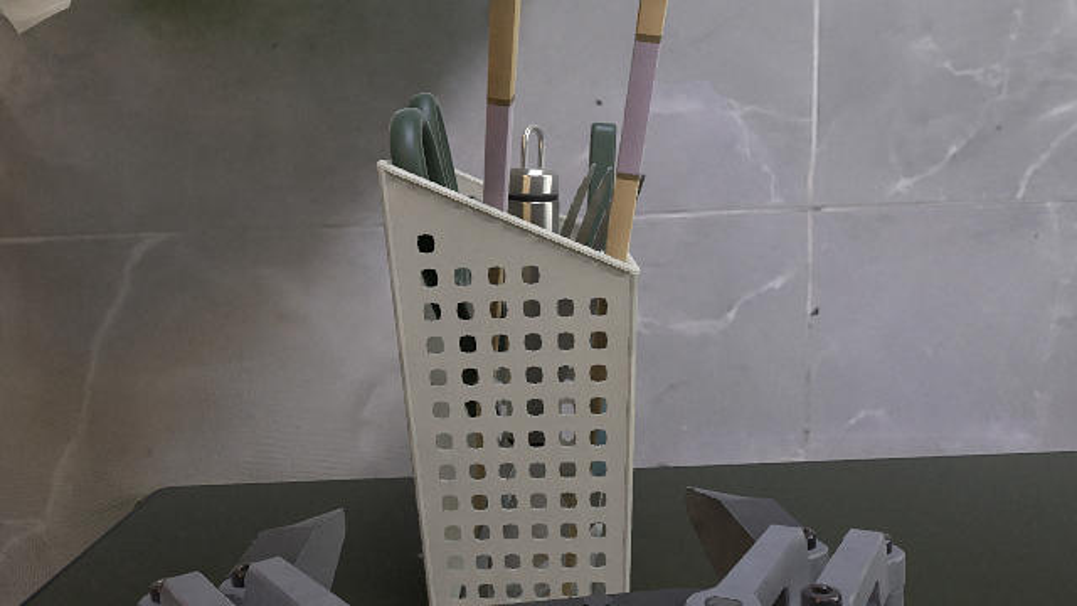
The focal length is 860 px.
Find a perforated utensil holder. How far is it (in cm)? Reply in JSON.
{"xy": [411, 207], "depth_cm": 25.0}
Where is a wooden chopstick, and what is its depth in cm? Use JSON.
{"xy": [628, 191], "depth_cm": 24.3}
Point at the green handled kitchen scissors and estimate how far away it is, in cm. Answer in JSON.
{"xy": [426, 155], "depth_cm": 27.9}
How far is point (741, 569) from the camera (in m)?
0.134
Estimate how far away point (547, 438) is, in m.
0.264
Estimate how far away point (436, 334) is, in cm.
25.8
